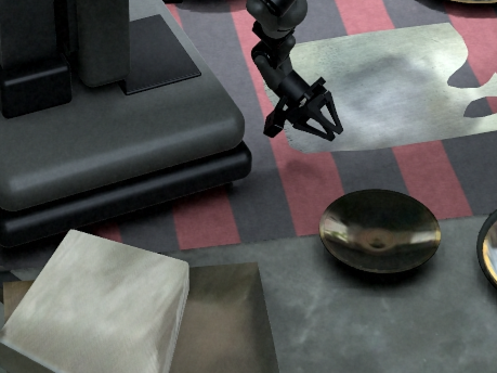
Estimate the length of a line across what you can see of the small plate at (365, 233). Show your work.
Real size ≈ 21.6 cm
Opposite edges: (319, 232), (440, 232)
Size in the image = 440 − 319 = 121 px
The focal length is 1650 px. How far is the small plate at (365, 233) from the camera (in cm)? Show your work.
Depth = focal length × real size ÷ size in the image = 1650 × 21.6 ÷ 121 = 294.5 cm
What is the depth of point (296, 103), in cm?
304.2
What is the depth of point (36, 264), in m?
2.92
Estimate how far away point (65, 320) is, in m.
2.33
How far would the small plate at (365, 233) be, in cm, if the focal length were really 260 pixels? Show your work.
Depth = focal length × real size ÷ size in the image = 260 × 21.6 ÷ 121 = 46.4 cm
